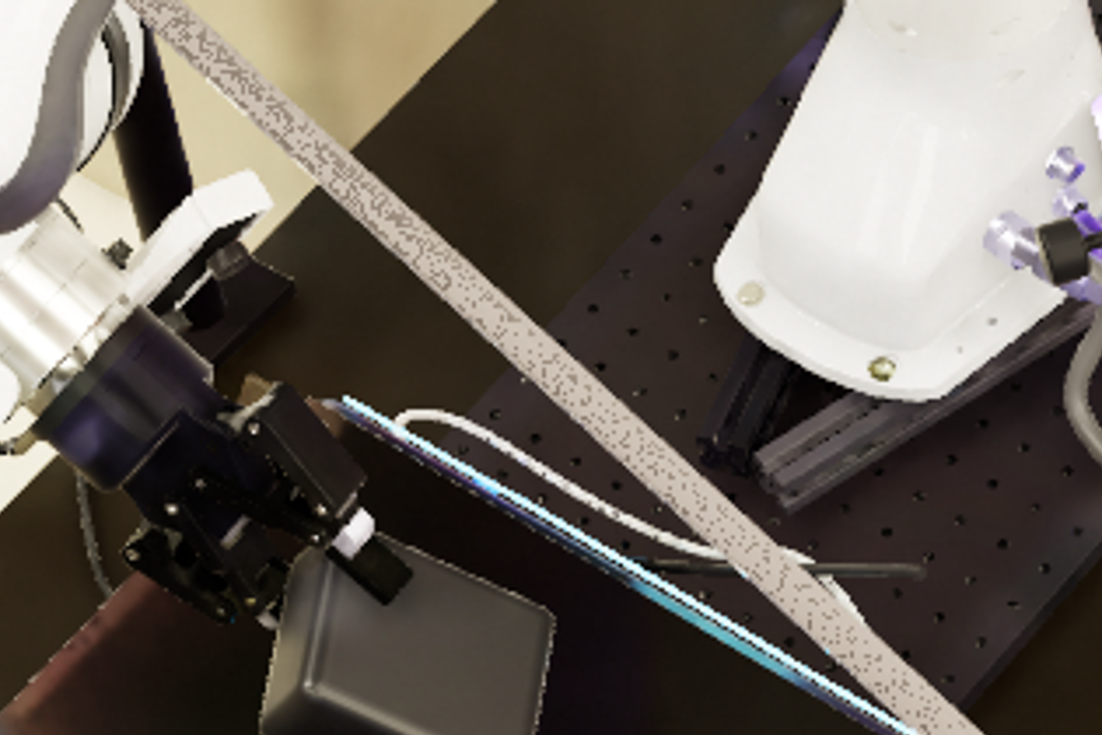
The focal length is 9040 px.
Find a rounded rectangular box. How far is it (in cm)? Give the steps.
Location: (344, 673)
Endpoints: (280, 618), (534, 730)
Size in pixels = √((534 - 280)² + (730 - 618)²) = 278 px
Real size ≈ 12.3 cm
Depth = focal length · real size / size in pixels = 9040 · 12.3 / 278 = 400.0 cm
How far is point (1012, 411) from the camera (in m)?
4.357
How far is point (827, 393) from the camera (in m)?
4.377
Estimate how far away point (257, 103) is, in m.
2.130
